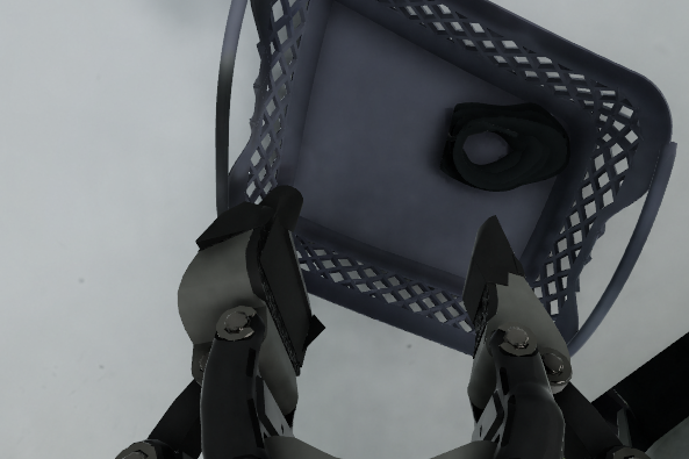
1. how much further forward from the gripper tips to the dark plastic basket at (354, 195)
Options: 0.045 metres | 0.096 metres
0.096 metres
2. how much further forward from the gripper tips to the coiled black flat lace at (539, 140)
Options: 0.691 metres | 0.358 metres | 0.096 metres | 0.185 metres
0.096 metres
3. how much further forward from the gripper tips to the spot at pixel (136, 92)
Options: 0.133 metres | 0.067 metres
0.133 metres
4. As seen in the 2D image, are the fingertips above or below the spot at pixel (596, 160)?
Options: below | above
below
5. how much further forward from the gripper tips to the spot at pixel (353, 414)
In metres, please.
0.014 metres
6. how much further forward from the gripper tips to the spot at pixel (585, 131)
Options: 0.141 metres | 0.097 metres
0.097 metres
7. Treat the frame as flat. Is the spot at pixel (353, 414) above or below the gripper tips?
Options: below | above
below
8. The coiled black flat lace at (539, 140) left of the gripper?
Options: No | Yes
No
